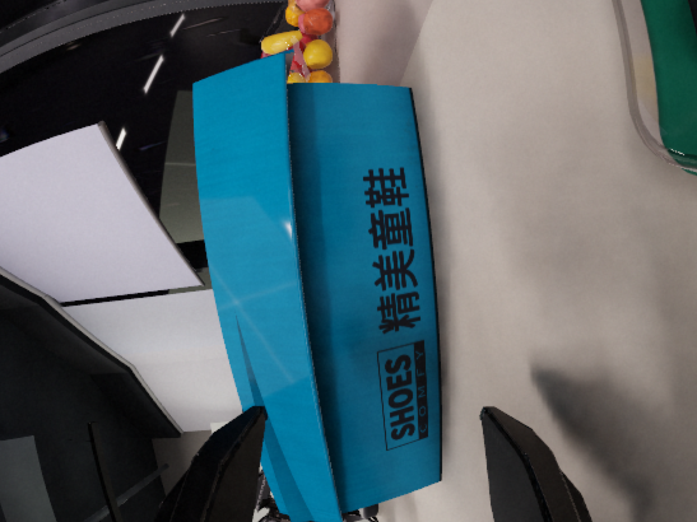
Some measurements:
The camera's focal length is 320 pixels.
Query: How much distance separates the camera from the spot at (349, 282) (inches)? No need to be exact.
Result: about 6 in
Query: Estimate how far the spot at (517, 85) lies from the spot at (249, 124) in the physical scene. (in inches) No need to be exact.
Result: about 4 in
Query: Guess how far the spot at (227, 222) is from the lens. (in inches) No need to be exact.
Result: about 5 in
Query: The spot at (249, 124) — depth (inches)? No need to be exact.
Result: about 5 in
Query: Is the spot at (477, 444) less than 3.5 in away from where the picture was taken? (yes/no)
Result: no
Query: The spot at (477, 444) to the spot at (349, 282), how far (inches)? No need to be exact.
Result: about 4 in
